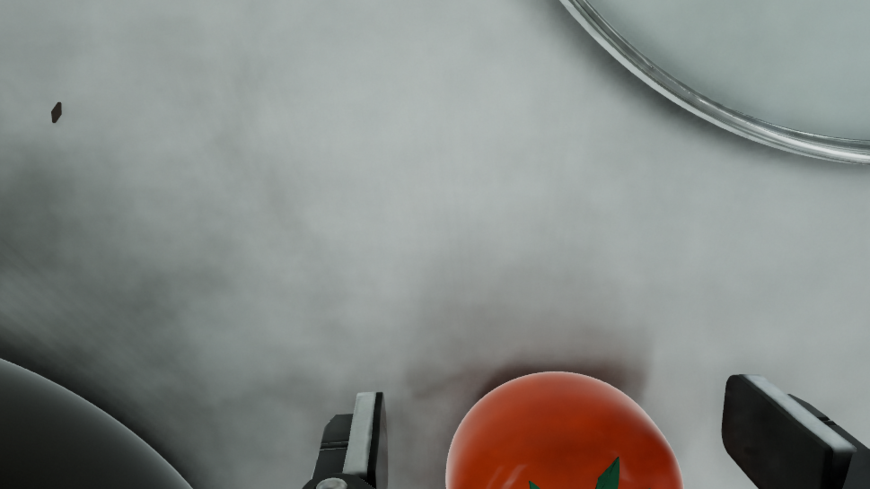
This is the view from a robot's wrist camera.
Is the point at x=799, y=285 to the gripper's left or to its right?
right
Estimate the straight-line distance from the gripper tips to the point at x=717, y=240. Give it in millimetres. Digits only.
63
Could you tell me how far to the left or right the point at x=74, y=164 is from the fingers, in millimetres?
123 left
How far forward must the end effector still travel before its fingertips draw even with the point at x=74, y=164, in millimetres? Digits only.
11
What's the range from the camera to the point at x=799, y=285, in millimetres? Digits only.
172
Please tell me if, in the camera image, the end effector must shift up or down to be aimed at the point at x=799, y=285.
up
